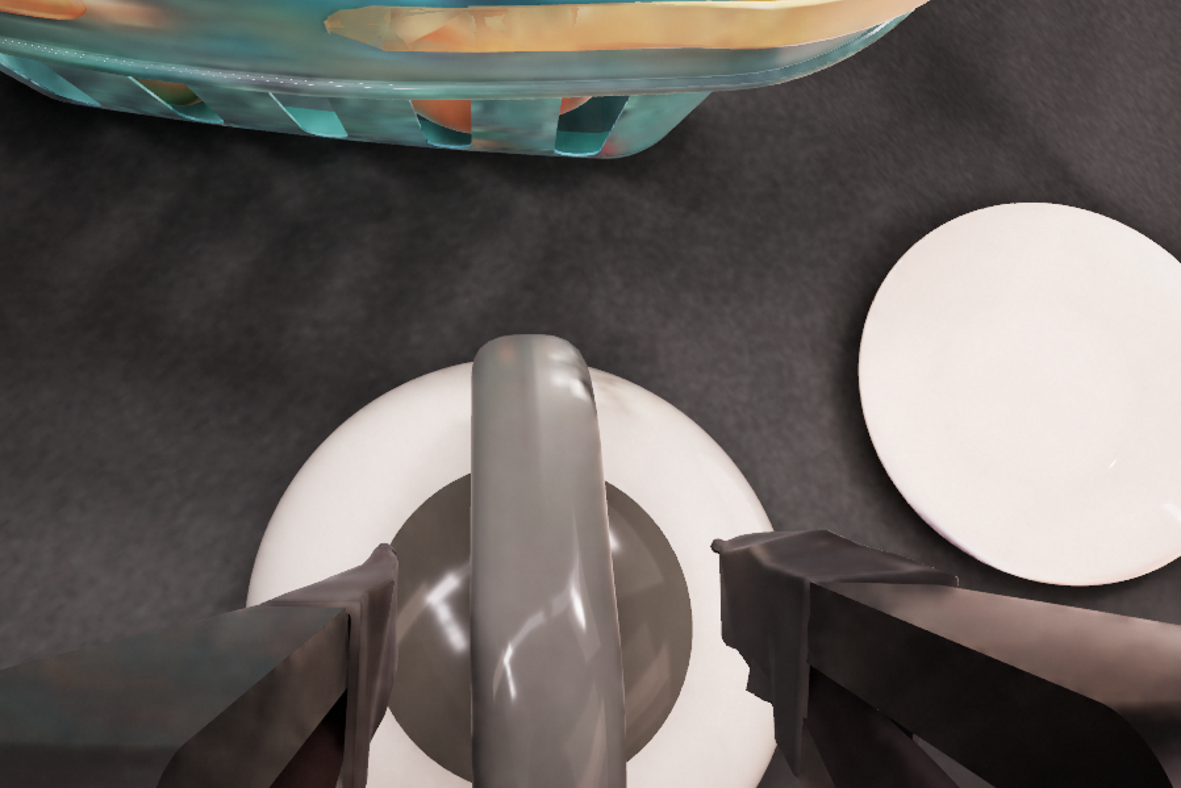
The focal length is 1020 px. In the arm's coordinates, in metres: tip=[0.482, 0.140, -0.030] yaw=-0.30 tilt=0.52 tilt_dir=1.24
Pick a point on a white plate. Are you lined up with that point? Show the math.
White plate: at (1059, 366)
Going straight down, the gripper lands at: (551, 582)
Offset right in the image ≈ 0.139 m
Offset up in the image ≈ 0.060 m
Image right, in the arm's axes = (cos(yaw), sin(yaw)) = (cos(-0.30), sin(-0.30)) = (0.955, -0.296)
Image up, in the arm's axes = (-sin(yaw), cos(yaw)) = (0.296, 0.955)
Move = offset right × image right + offset up × image up = 0.139 × (0.955, -0.296) + 0.060 × (0.296, 0.955) = (0.151, 0.016) m
Goal = tip + move = (0.482, 0.140) + (0.151, 0.016) = (0.633, 0.156) m
Distance to move = √(0.151² + 0.016²) = 0.152 m
Lined up (within 0.02 m)? 0.152 ≥ 0.02, so no
